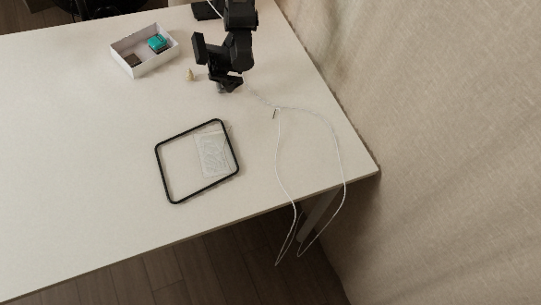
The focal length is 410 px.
Operator: the white bin at pixel (x=128, y=46) further than 200 centimeters from cam
Robot: no
Operator: What depth does the camera see the spot at (x=444, y=67) at (centimetres)?
Robot: 85.8
Operator: What is the distance between the camera and the spot at (x=282, y=301) (centimetres)?
Robot: 167.1
Operator: What distance separates the spot at (x=529, y=150) from the camera (centimetres)?
Robot: 73.6
Operator: More than 71 centimeters between the camera and the spot at (x=446, y=149)?
Robot: yes
Operator: the depth at the spot at (x=518, y=130) (centimetres)?
Robot: 74.7
